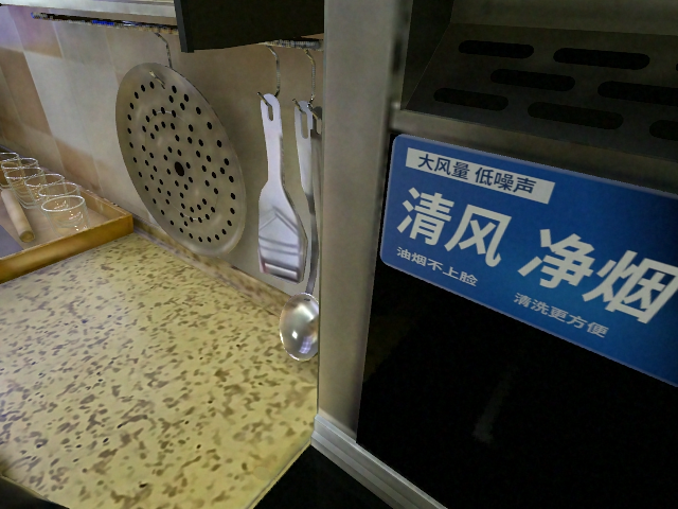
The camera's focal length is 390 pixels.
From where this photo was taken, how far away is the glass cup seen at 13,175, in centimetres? About 69.6 cm.
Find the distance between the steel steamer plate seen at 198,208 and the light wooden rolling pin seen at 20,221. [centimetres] About 36.2 cm.
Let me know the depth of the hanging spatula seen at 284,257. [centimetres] About 41.3 cm.
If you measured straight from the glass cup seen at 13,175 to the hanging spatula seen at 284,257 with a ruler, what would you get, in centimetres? About 61.5 cm.
